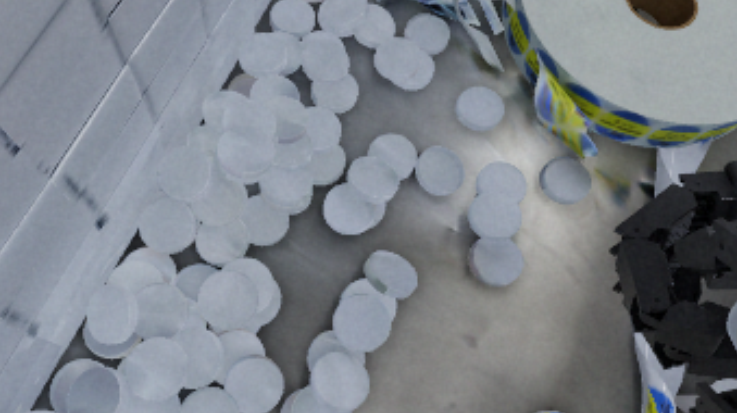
> What is the distance between the camera and the round lid at (385, 29) in inches?
24.5 inches
> closest to cam between the surface at (514, 242) and the surface at (142, 46)?
the surface at (142, 46)
> Distance of the surface at (438, 14) from the lens in inches?
26.0 inches
> Estimate how far from the lens the surface at (22, 218) is. Give it in inches.
12.4 inches
> Judge whether the surface at (581, 20) lies more than 60 inches away from the camera.
no
